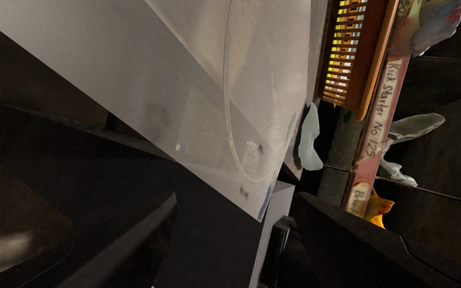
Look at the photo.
**Question:** Does the end effector need a leftward or rightward shift to align with the orange basket seen at (372,53)?
**Answer:** right

**Question:** to point at the spot at pixel (193,278) how must the gripper move in left right and up down
Measure in mm.
**Answer:** 40 millimeters to the left, then 149 millimeters down

**Question:** How far away along the pointing direction is the grey green rag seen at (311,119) from the gripper fingertips (mm)?
**Answer:** 141 millimeters

**Question:** Which of the spot at pixel (98,149) and the spot at pixel (162,280) has the smaller distance to the fingertips?
**Answer:** the spot at pixel (162,280)

**Question:** How far forward until the jaws are level with the orange basket seen at (372,53) (mm)?
**Answer:** 173 millimeters

**Question:** With 100 millimeters more along my pointing direction, would I still be short of the spot at pixel (193,278)? Return a boolean.
**Answer:** false

**Question:** In the end effector frame, what up/down move lines me up with the orange basket seen at (372,53) (mm)?
**Answer:** 59 millimeters up

**Question:** Determine whether the gripper is lined up with the grey green rag to a tolerance of 40 millimeters. Return a boolean.
**Answer:** false

